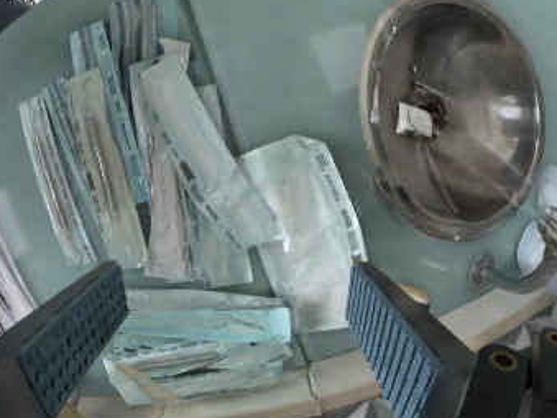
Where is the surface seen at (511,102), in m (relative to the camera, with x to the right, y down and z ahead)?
(0.327, -0.152, 0.300)

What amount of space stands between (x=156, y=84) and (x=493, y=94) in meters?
0.429

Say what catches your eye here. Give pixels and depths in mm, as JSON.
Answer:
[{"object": "sterilization pouch", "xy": [48, 173], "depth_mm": 228}, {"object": "steel sink", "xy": [451, 193], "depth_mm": 359}, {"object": "wide pale pouch", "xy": [326, 213], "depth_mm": 256}]

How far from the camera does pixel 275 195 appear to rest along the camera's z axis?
0.834 ft

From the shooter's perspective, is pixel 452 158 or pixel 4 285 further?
pixel 452 158

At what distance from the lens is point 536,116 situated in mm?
267

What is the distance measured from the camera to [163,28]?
20.9 cm

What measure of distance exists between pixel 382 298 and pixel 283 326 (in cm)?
20.3

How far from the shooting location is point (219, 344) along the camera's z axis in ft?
0.935

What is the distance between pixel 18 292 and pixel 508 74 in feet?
2.310

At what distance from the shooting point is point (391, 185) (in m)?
0.268

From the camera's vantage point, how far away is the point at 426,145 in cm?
38.1

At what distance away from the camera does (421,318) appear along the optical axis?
0.209 ft

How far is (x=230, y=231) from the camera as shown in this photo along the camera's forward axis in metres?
0.257

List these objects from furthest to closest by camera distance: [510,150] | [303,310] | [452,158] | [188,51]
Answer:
[452,158] > [510,150] > [303,310] > [188,51]

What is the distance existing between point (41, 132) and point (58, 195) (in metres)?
0.068

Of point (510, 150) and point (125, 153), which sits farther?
point (510, 150)

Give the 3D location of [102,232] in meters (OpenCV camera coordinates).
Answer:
(-0.170, 0.021, 0.247)
